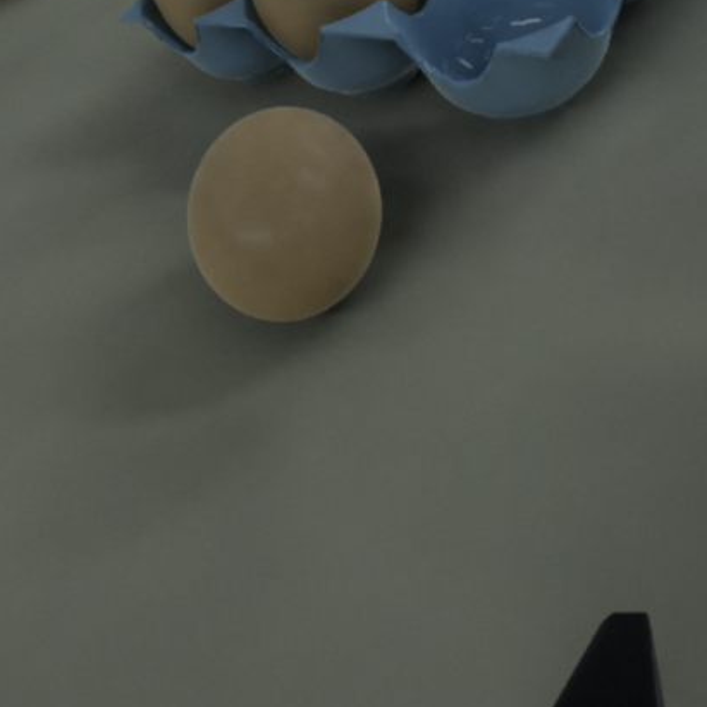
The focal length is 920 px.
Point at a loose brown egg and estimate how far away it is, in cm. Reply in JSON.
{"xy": [293, 260], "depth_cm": 17.1}
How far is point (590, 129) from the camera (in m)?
0.210
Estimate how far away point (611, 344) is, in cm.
16.4
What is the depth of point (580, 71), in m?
0.202
